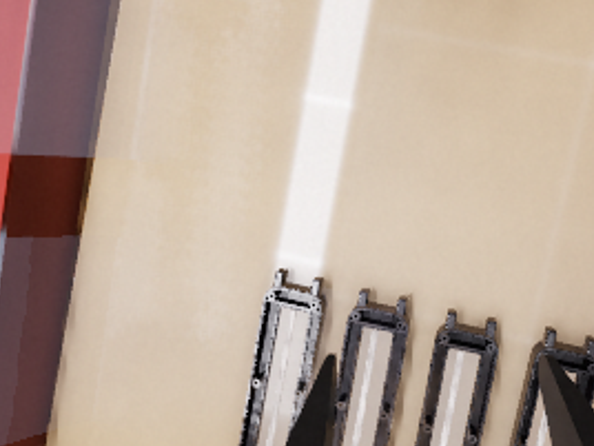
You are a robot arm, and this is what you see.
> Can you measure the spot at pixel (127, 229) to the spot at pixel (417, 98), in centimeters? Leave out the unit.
17.4
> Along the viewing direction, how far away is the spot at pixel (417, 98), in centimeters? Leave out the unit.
26.3
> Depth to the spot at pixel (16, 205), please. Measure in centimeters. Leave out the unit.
28.3
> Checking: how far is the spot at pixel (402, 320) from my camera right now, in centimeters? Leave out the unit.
26.5
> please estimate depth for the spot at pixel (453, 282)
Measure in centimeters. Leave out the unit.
26.8
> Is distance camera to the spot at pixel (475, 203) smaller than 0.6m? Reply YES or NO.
YES.
